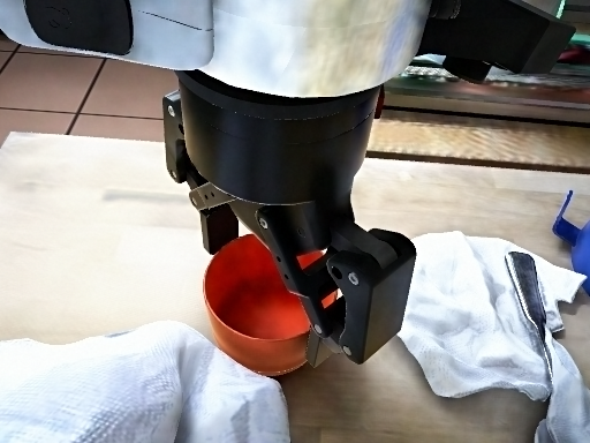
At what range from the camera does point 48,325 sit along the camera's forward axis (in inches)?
12.89

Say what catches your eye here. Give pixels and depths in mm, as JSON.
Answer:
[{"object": "white napkin", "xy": [471, 294], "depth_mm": 347}]

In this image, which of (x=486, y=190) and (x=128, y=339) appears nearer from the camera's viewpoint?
(x=128, y=339)

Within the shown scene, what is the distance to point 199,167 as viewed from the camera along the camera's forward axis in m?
0.20

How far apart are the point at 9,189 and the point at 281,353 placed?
0.25m

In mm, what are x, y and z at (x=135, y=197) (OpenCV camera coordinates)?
(-118, -17, 402)

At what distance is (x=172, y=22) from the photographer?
0.15 metres

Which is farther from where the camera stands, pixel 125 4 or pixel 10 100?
pixel 10 100

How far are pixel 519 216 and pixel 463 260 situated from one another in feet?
0.27

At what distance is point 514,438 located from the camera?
0.975ft

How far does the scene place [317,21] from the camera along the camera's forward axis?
5.44 inches

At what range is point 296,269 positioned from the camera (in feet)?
0.77

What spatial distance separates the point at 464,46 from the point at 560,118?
16.77 inches

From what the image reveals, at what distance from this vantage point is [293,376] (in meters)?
0.31

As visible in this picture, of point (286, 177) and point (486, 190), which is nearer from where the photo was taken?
point (286, 177)

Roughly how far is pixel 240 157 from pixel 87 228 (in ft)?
0.77

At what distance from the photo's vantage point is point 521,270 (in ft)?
1.21

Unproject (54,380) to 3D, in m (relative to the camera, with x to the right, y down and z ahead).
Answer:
(-0.087, 0.058, 0.198)
